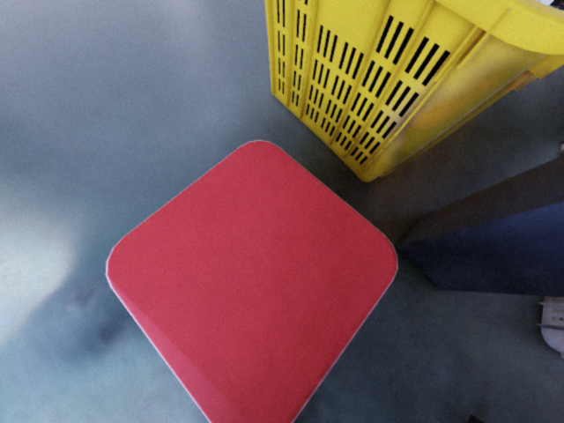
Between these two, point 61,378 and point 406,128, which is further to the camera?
point 61,378

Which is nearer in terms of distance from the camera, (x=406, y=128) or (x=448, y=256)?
(x=406, y=128)

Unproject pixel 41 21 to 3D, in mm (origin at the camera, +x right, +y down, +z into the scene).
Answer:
(-920, -727, 744)

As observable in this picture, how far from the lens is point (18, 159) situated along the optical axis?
547mm

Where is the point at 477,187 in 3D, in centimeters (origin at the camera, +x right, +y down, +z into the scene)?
(58.4, -7.3, 58.2)

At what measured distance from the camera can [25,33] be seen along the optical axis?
2.361ft

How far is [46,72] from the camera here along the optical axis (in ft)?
2.163

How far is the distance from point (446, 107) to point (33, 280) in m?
0.894

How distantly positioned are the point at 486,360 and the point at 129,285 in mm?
706

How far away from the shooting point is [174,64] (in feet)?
2.290

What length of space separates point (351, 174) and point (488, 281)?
0.368m

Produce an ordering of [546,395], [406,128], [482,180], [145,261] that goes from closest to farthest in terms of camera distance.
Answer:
[145,261] < [406,128] < [546,395] < [482,180]

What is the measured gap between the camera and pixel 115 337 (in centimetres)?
41.8

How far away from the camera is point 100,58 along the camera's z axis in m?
0.692

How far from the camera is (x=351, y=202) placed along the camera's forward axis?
548mm

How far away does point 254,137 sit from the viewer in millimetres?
607

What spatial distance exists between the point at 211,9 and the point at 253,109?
575mm
